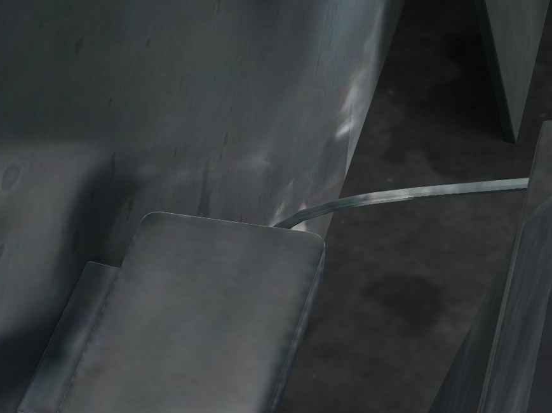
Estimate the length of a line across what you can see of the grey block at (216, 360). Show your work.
Real size ≈ 8.7 cm
Opposite edges: (97, 320), (287, 384)
Size in pixels = √((287 − 97)² + (384 − 320)²) = 200 px
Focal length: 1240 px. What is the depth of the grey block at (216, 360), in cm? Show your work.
Depth = focal length × real size / size in pixels = 1240 × 8.7 / 200 = 53.9 cm
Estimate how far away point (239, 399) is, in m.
0.512
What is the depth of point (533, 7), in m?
1.650
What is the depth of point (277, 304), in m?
0.541
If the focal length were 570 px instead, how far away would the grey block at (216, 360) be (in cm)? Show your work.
Depth = focal length × real size / size in pixels = 570 × 8.7 / 200 = 24.8 cm
